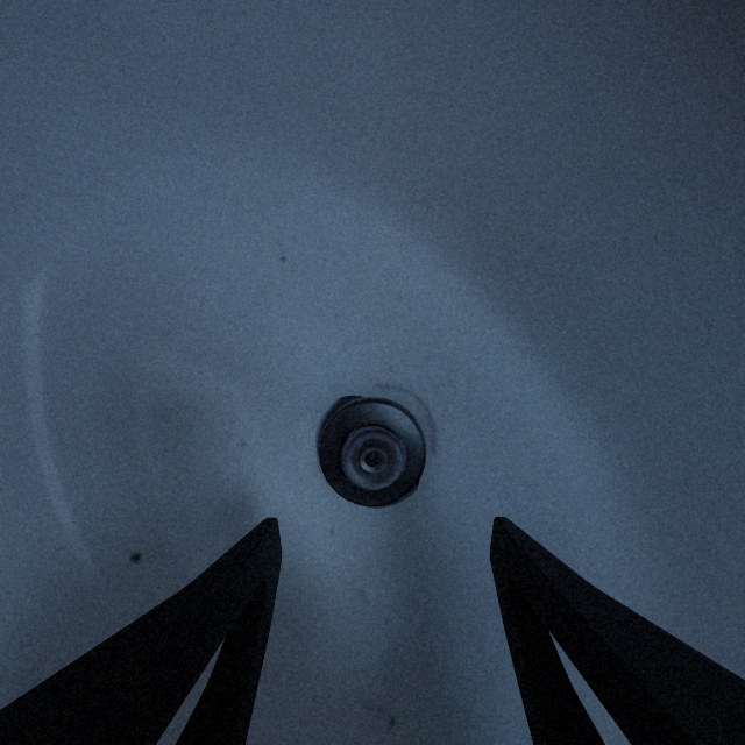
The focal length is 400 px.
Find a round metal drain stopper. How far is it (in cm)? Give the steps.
Location: (375, 472)
Edge pixels: (373, 397), (373, 506)
Span in pixels = 506 - 397 = 109 px
True span ≈ 4.8 cm
Depth = focal length * true span / span in pixels = 400 * 4.8 / 109 = 17.6 cm
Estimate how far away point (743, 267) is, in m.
0.081
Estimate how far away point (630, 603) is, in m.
0.149
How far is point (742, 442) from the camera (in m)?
0.103
